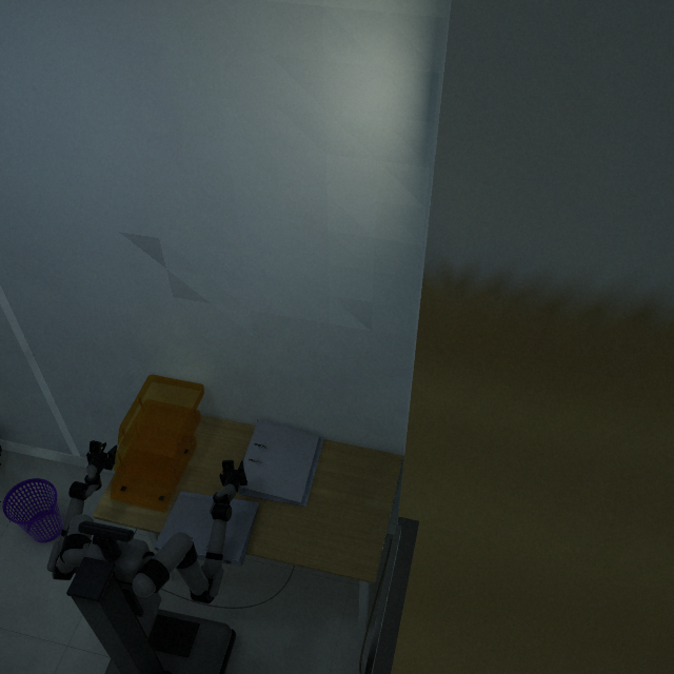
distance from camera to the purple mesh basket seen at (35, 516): 3.8 m
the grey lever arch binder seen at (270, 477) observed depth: 3.1 m
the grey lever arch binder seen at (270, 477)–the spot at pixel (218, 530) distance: 0.4 m
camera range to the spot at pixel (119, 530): 2.3 m
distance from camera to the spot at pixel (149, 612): 2.6 m
